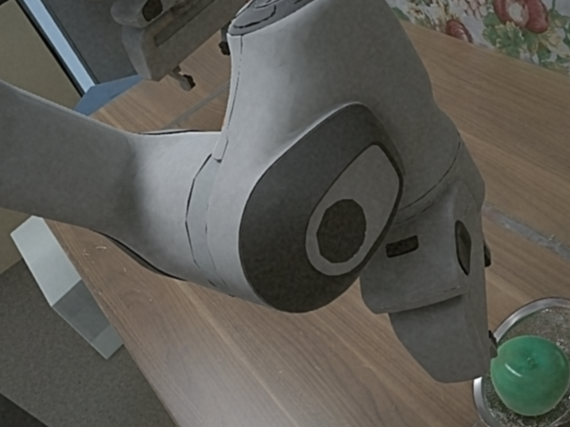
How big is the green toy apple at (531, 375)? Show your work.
Actual size ≈ 7.4 cm
Edges: (513, 338), (549, 410)
Apparent size = √((549 - 513)² + (410 - 338)²) = 80 px
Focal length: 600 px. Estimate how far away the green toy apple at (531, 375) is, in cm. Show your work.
Depth = focal length · actual size / apparent size = 600 · 7.4 / 80 = 55.5 cm
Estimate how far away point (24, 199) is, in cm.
31.3
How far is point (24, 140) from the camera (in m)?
0.303
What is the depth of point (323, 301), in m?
0.316
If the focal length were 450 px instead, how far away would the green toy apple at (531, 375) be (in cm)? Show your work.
Depth = focal length · actual size / apparent size = 450 · 7.4 / 80 = 41.6 cm
